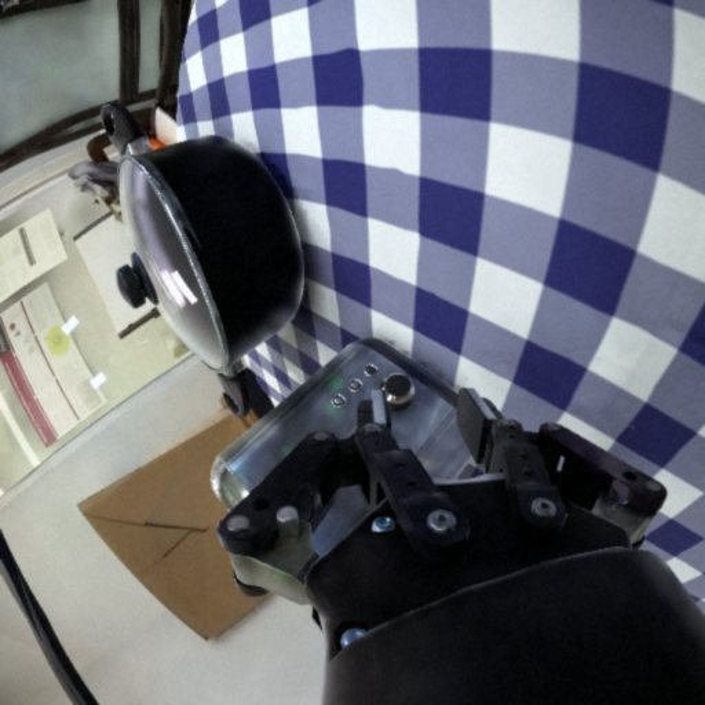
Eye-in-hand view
From this vantage point, how far off is the black cooking pot at x=234, y=245? A rough figure will do. Tell me briefly.
I'd estimate 24 cm.

From this vantage point, how far off is the glass pot lid at x=152, y=227? A rough figure will do. Tell me briefly.
I'd estimate 22 cm.

From this vantage point, how far off is pixel x=401, y=459? A rough figure will do. Tell me briefly.
I'd estimate 10 cm.

From this vantage point, how far off is pixel x=646, y=481? A rough figure will do. Tell me briefly.
I'd estimate 8 cm.

From this vantage point, how far off is pixel x=53, y=463? A rough figure will do. Tell me briefly.
I'd estimate 85 cm.

From this vantage point, how far off is pixel x=423, y=134? A rough figure will do. Tell me briefly.
I'd estimate 17 cm.

What is the depth value of pixel x=311, y=189? A rough figure will do. Tell me briefly.
The depth is 26 cm.

